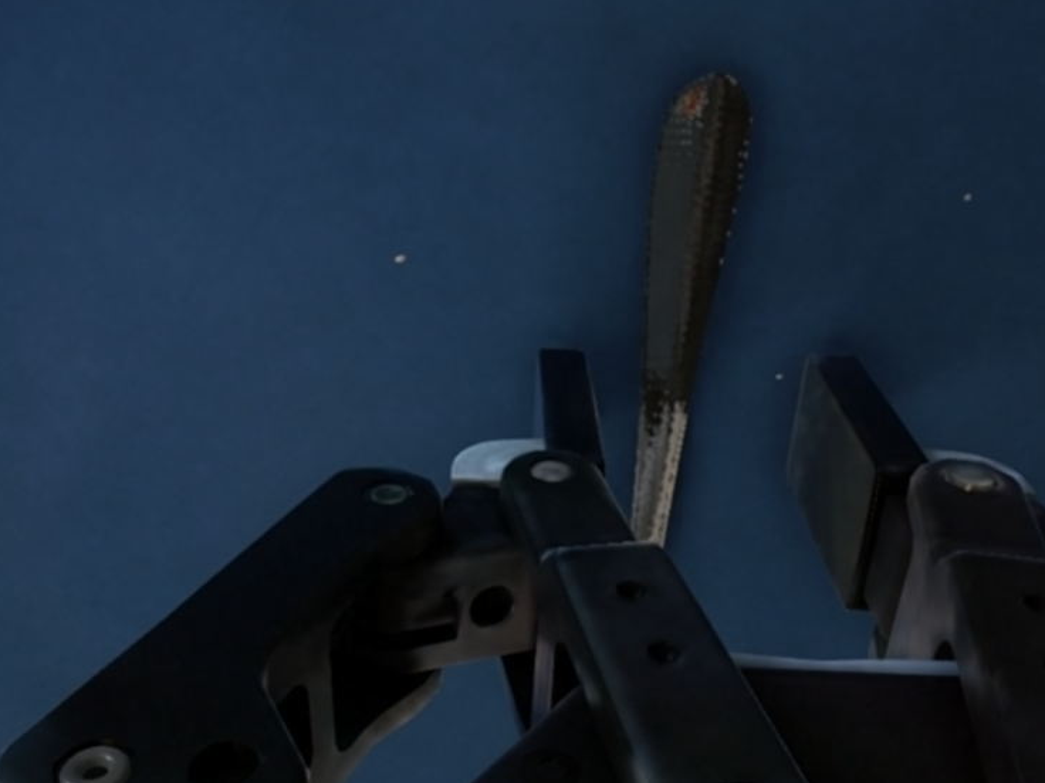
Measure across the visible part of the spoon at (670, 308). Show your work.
Physical size ~ 6.5 cm
Endpoints: (633, 496), (718, 72)
Size in pixels = sqrt((718 - 633)**2 + (496 - 72)**2) = 432 px
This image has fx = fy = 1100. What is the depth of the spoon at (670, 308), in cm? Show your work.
Distance = focal length * physical size / size in pixels = 1100 * 6.5 / 432 = 16.6 cm
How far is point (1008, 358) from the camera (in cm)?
17.3
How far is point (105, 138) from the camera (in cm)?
16.1
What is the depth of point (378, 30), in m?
0.153
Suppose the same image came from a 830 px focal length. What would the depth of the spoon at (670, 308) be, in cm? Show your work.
Distance = focal length * physical size / size in pixels = 830 * 6.5 / 432 = 12.5 cm
